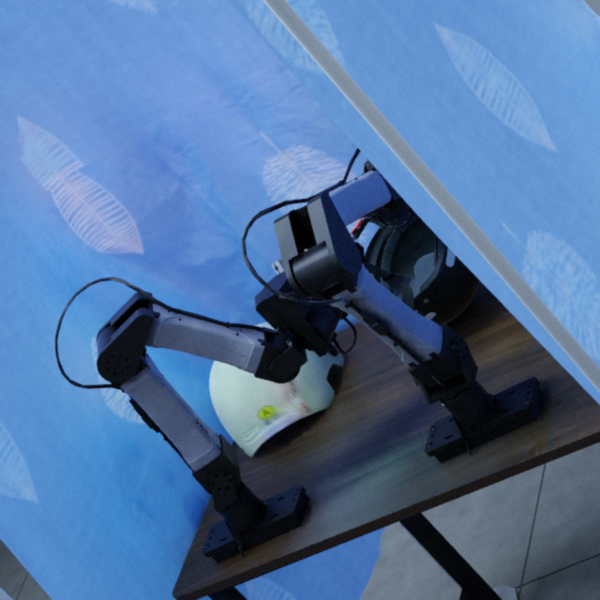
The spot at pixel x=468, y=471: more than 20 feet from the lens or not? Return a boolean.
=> false
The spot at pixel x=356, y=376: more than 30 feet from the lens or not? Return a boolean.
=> false
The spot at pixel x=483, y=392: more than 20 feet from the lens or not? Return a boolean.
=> false
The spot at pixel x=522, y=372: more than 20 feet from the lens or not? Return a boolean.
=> false
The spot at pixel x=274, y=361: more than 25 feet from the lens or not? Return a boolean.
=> false
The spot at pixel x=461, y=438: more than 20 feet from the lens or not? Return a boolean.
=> false
